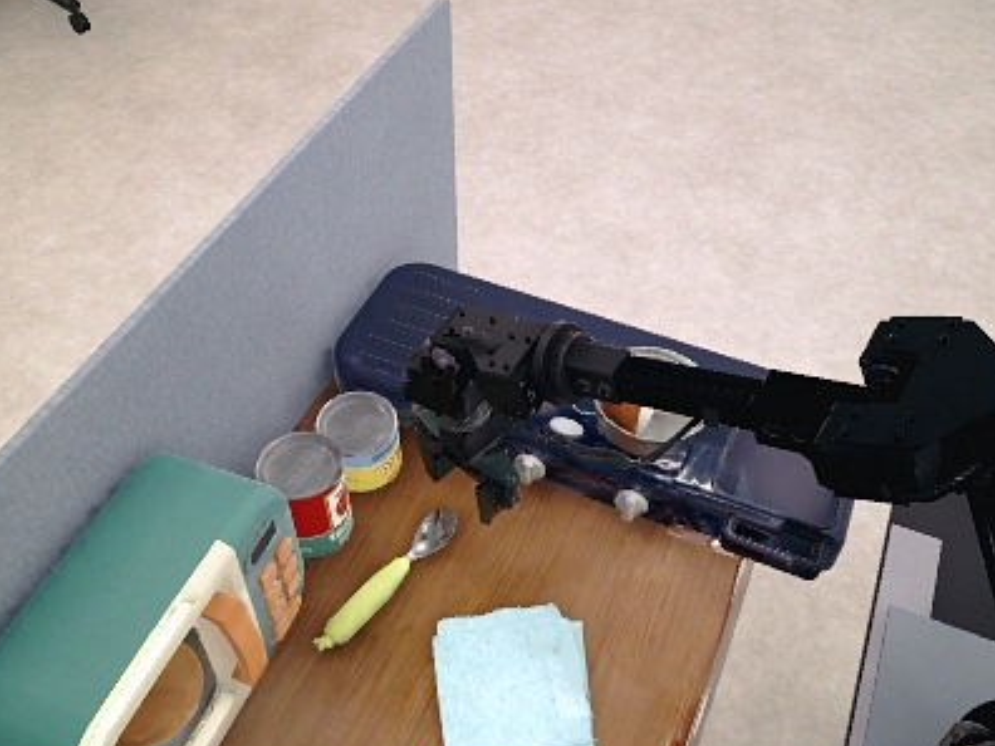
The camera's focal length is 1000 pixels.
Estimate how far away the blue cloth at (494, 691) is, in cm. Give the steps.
Physical size ≈ 11.2 cm
Edges: (437, 699), (587, 680)
Apparent size = √((587 - 437)² + (699 - 680)²) = 151 px
Depth = focal length · physical size / apparent size = 1000 · 11.2 / 151 = 74.2 cm
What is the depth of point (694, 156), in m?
2.303
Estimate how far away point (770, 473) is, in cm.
85.7
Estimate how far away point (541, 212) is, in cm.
216.7
